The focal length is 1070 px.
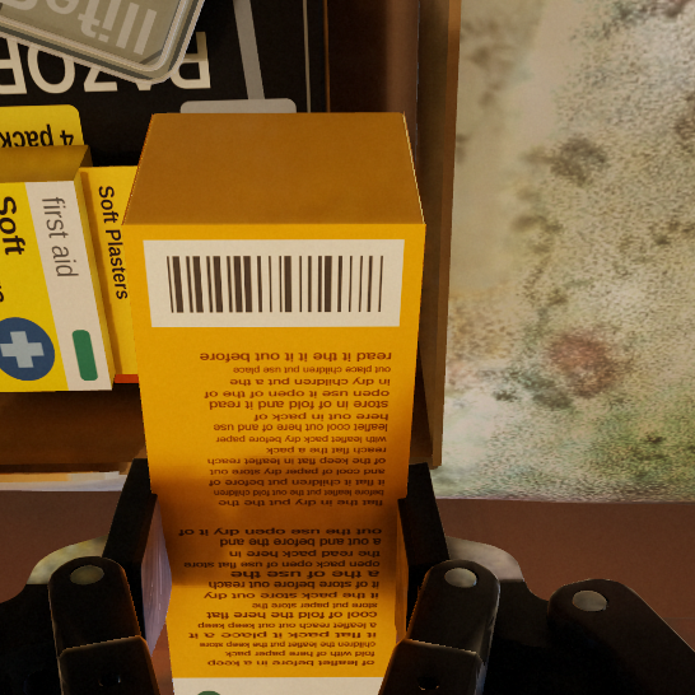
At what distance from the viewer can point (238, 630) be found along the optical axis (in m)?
0.216

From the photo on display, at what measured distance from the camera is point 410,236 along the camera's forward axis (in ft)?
0.535

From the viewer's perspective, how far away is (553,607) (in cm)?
16.2

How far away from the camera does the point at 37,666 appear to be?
6.33 inches

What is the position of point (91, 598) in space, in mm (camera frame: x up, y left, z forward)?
(-38, 39, 160)

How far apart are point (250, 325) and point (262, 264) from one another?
0.012 metres

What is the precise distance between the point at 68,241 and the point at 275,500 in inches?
5.90

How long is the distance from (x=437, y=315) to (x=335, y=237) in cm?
16.2

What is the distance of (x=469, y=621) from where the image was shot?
0.516 ft

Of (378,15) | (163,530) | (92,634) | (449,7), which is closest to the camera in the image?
(92,634)

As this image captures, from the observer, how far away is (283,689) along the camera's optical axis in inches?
8.98

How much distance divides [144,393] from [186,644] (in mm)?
66

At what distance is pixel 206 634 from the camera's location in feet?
0.711

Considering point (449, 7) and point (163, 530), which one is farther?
point (449, 7)

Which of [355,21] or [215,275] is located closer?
[215,275]

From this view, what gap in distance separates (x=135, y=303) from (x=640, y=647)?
91mm

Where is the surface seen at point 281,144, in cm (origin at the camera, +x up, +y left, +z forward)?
(3.5, 1.1, 18.3)

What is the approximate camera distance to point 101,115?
0.317m

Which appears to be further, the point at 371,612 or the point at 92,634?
the point at 371,612

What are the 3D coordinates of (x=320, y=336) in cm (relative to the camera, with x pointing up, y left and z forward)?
(0.2, 0.4, 17.4)

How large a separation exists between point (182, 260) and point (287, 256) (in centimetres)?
1.6

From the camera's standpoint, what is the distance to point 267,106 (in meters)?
0.316

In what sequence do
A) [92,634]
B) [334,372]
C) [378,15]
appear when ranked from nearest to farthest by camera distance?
[92,634] → [334,372] → [378,15]
